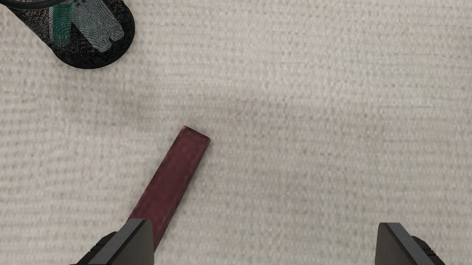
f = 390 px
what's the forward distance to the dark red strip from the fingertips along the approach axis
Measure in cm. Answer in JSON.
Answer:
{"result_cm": 18.8}
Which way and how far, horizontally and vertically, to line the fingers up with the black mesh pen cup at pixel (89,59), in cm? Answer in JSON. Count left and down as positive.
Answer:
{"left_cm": 17.4, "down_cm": -7.2}
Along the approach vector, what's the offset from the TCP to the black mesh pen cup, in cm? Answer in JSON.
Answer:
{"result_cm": 25.4}
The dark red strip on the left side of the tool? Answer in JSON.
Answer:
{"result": true}
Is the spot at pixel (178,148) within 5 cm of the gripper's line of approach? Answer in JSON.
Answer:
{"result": false}
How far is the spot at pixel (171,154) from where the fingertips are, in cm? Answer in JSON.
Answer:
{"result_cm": 22.1}
